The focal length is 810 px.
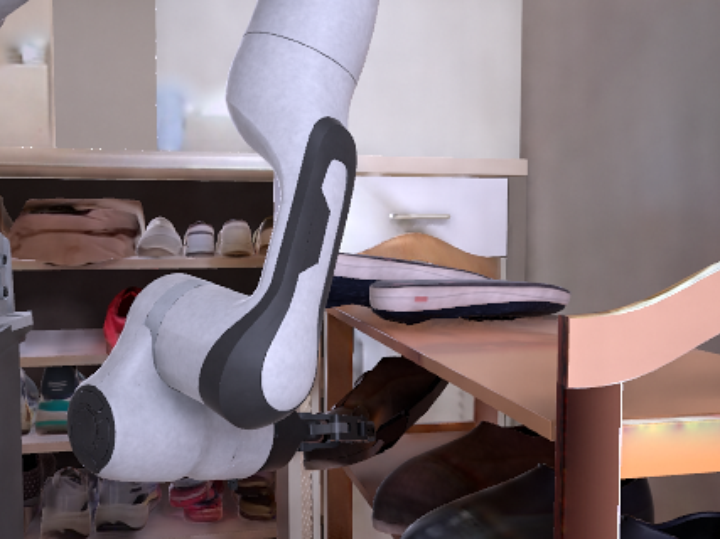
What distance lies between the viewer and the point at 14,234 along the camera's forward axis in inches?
55.24

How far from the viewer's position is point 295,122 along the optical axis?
66.2 cm

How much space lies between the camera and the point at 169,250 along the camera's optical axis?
4.727 feet

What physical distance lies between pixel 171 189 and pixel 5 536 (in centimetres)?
106.2

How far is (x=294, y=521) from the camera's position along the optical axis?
117.9cm

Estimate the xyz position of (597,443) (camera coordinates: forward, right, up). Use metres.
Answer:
(0.448, 0.131, -0.096)

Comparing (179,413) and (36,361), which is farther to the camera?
(36,361)

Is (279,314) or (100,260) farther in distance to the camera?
(100,260)

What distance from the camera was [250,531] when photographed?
4.893 ft

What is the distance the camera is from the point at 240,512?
5.072ft

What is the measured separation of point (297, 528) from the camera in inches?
47.76

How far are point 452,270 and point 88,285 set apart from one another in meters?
1.004

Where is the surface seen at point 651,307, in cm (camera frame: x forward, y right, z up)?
(44.9, 16.1, -2.1)

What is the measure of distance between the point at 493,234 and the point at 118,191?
31.17 inches

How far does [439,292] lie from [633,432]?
0.409 metres

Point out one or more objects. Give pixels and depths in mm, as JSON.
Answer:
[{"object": "pinkish-brown cloth", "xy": [39, 223], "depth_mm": 1395}, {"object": "small white sneaker", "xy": [196, 241], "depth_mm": 1470}]

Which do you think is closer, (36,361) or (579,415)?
(579,415)

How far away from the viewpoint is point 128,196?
1.729 meters
